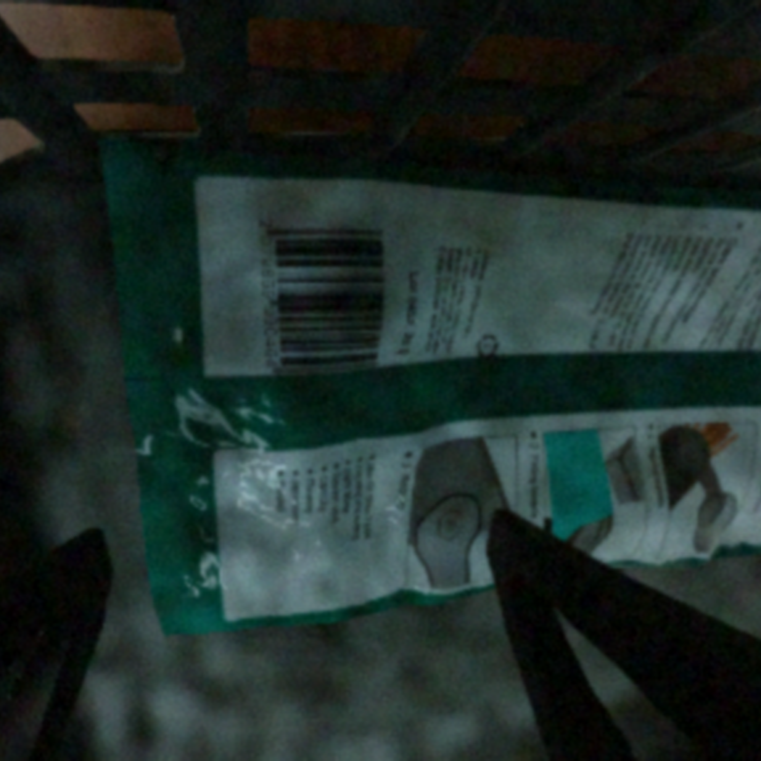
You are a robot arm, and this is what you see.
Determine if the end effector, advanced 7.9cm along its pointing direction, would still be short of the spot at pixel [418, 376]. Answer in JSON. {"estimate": false}
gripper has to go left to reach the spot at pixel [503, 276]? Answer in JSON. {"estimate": false}
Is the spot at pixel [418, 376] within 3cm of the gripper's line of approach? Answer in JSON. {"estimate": false}
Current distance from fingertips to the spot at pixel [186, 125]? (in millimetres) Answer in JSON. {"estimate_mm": 127}
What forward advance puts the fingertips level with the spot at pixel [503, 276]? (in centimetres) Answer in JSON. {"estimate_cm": 4.3}
